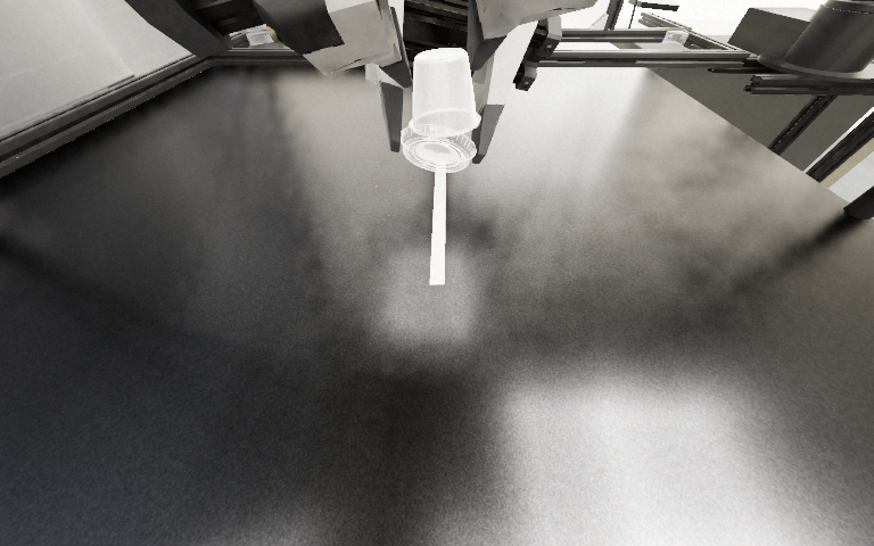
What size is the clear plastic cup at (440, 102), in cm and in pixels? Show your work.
True size ~ 4.8 cm
Edges: (429, 50), (448, 137)
Apparent size = sqrt((448 - 429)**2 + (137 - 50)**2) = 89 px
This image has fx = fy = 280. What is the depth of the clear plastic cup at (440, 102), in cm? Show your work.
Depth = focal length * true size / apparent size = 280 * 4.8 / 89 = 15.1 cm
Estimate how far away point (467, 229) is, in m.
0.208
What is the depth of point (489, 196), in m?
0.235
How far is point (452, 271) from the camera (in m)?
0.182
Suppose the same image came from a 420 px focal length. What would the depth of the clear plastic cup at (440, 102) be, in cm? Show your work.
Depth = focal length * true size / apparent size = 420 * 4.8 / 89 = 22.7 cm
